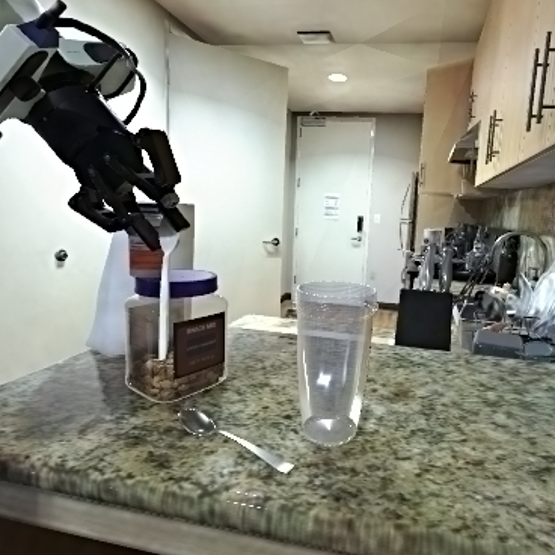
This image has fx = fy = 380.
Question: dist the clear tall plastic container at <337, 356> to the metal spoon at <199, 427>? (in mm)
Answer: 209 millimeters

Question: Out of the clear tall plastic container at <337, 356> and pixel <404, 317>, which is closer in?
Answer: the clear tall plastic container at <337, 356>

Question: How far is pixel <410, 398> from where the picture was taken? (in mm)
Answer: 570 millimeters

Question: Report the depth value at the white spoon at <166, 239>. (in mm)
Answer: 472 millimeters

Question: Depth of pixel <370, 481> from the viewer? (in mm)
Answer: 402 millimeters

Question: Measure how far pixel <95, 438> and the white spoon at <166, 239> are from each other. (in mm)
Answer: 254 millimeters

